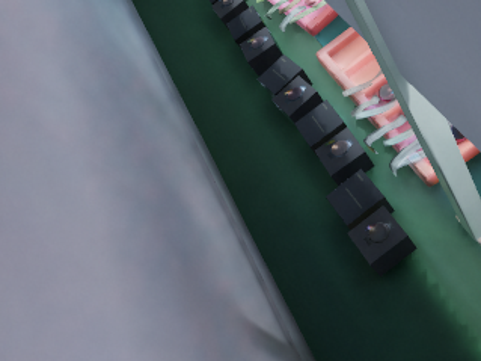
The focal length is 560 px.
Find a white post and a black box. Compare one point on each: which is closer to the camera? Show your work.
White post: pixel (438, 135), depth ≈ 79.9 cm
Black box: pixel (251, 24), depth ≈ 158.8 cm
Compare the depths: 79.9 < 158.8
Closer: white post
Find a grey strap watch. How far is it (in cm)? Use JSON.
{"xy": [376, 135], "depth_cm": 122.8}
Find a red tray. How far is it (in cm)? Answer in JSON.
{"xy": [315, 21], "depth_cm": 151.6}
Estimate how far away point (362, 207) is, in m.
1.120
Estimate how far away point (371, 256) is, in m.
1.062
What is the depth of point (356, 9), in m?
0.617
